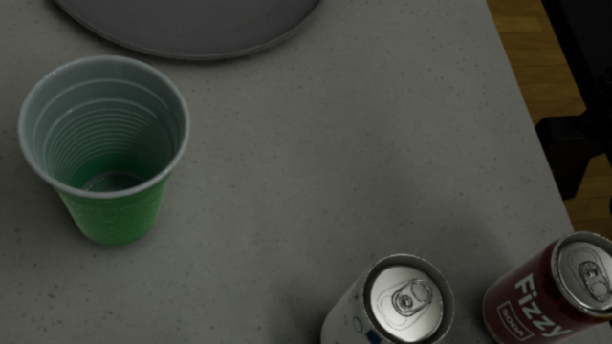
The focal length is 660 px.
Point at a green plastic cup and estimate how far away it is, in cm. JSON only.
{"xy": [103, 148], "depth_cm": 44.4}
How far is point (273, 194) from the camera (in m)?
0.492
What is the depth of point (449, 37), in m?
0.600
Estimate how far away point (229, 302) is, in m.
0.448
